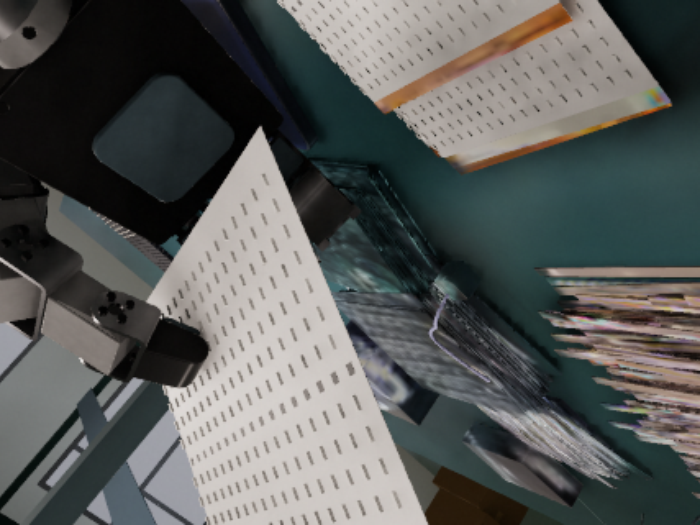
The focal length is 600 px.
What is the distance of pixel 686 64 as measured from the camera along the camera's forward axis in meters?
0.278

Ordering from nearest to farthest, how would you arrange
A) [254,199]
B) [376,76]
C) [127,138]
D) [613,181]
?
[254,199]
[127,138]
[613,181]
[376,76]

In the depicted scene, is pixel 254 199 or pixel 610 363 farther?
pixel 610 363

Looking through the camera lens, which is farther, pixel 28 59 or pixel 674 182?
pixel 674 182

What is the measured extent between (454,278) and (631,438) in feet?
0.968

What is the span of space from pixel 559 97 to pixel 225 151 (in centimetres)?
17.9

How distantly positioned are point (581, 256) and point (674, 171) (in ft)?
0.412

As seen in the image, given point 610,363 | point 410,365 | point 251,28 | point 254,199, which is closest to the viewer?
point 254,199

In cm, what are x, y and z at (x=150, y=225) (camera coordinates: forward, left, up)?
(32.1, 10.8, 2.0)

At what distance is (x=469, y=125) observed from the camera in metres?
0.387

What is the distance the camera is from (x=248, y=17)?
0.459 meters

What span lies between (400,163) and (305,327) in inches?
12.59

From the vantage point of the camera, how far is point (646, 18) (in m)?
0.271

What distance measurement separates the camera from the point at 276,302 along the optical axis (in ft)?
0.701

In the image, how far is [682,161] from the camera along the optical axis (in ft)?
1.058

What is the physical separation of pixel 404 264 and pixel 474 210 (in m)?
0.110

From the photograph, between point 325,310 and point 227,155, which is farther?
point 227,155

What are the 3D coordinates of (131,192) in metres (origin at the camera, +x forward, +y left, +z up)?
(0.300, 0.110, 0.035)

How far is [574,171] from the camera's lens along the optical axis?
379 mm

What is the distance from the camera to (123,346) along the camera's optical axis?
25.1 centimetres

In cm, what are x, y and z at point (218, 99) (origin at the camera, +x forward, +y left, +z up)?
(29.5, 6.5, 8.1)

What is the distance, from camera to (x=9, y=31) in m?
0.216

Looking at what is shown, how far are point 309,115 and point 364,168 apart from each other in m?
0.068
